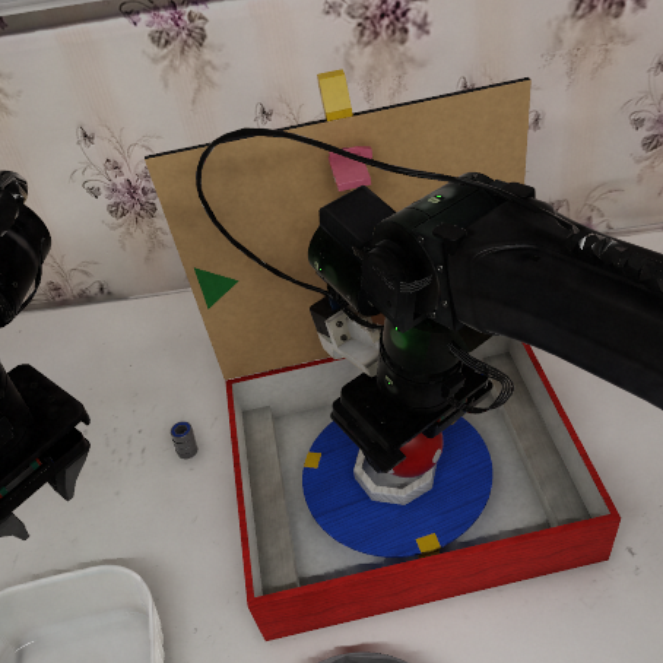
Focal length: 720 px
Prompt: Where along the depth axis is the spot at pixel (56, 376), counting from the camera?
[A] 29.9 centimetres
[B] 50.7 centimetres
[C] 85.9 centimetres
[D] 145.5 centimetres
Response: C

Prompt: Has the spot at pixel (603, 508) got more than 100 centimetres of space between it and the camera?
[A] No
[B] Yes
Response: A

Prompt: Guess how far the spot at pixel (593, 606) is from the lens.
[A] 14.2 centimetres
[B] 28.5 centimetres
[C] 57.1 centimetres
Response: C

Prompt: What's the depth to the spot at pixel (560, 253)?
[A] 9.4 centimetres
[B] 17.9 centimetres
[C] 34.3 centimetres
Response: C

Prompt: Estimate the distance between the camera and the spot at pixel (545, 532).
[A] 55.1 centimetres
[B] 14.3 centimetres
[C] 28.0 centimetres
Response: A

